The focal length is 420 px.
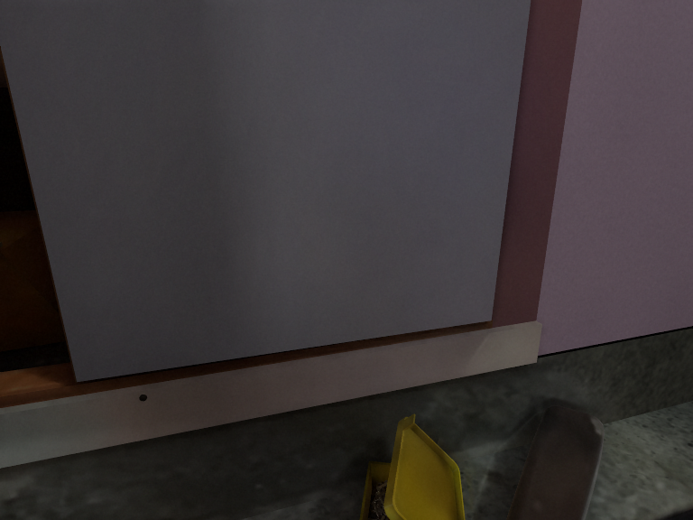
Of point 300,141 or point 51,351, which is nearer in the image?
point 300,141

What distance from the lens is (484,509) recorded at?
394 millimetres

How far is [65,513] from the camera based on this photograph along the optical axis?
0.331 metres

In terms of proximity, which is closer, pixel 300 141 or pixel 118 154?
pixel 118 154

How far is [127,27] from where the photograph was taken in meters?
0.251

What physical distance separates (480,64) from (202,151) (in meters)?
0.219

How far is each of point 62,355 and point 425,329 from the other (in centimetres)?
34.5

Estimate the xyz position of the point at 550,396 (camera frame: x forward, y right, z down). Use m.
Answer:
(0.464, 0.225, 0.151)

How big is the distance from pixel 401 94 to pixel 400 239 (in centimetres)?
11.2

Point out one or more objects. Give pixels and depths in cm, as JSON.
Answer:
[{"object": "brown elongated block", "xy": [559, 455], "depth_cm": 38.5}]

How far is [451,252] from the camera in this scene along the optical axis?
1.202 ft

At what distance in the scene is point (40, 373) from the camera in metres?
0.321

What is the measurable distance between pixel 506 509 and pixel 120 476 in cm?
34.0

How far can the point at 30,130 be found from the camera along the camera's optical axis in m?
0.251

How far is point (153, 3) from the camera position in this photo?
0.824 ft

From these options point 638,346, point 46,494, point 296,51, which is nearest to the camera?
point 296,51

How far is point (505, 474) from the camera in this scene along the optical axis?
1.422ft

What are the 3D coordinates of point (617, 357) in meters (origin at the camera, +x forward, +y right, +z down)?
(0.479, 0.309, 0.111)
